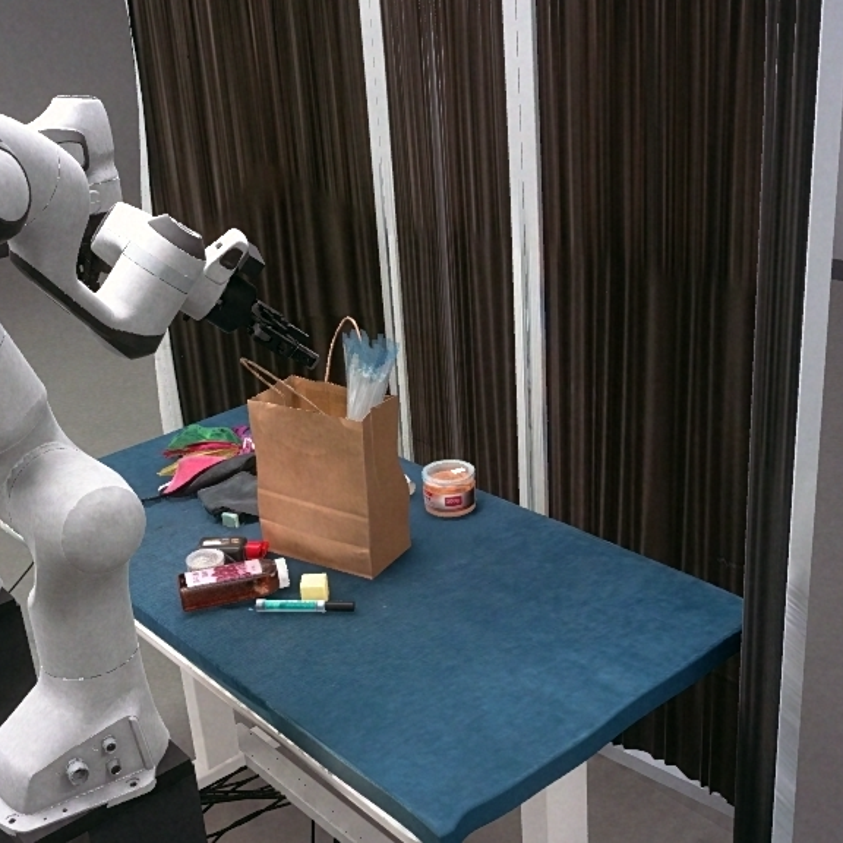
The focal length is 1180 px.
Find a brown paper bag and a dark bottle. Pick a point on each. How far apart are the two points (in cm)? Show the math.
Brown paper bag: at (302, 436), depth ≈ 169.2 cm
Dark bottle: at (196, 589), depth ≈ 166.3 cm
Offset across the image ≈ 26.1 cm
Depth offset = 169.2 - 166.3 = 2.9 cm
Straight-line distance = √(offset across the image² + depth offset²) = √(26.1² + 2.9²) = 26.3 cm
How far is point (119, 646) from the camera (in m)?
1.284
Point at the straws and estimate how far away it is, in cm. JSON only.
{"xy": [375, 381], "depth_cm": 163.5}
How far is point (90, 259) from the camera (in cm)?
190.1
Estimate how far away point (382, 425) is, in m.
1.688
